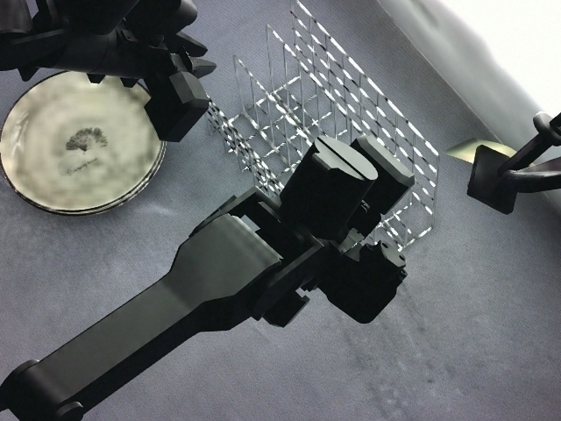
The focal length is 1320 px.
What is the direct line distance between the wire dish rack at 301,106 and the surface at 149,182? -> The distance of the wire dish rack at 301,106 from the surface at 149,182 is about 0.18 meters.
Looking at this photo, what's the depth of the surface at 413,286? -> From the look of it, the surface at 413,286 is 1.34 meters from the camera.
Tell me the distance from the camera to the wire dish rack at 301,106. -> From the lens, the wire dish rack at 301,106 is about 1.40 meters away.
Along the viewing direction, how far away is the surface at 121,35? -> The photo places the surface at 121,35 at a depth of 1.21 meters.
